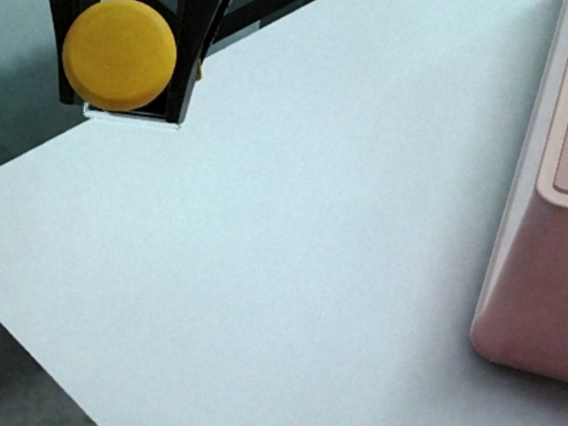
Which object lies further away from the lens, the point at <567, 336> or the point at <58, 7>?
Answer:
the point at <567, 336>
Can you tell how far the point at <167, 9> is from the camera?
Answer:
0.897 m
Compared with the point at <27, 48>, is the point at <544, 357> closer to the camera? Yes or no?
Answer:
yes
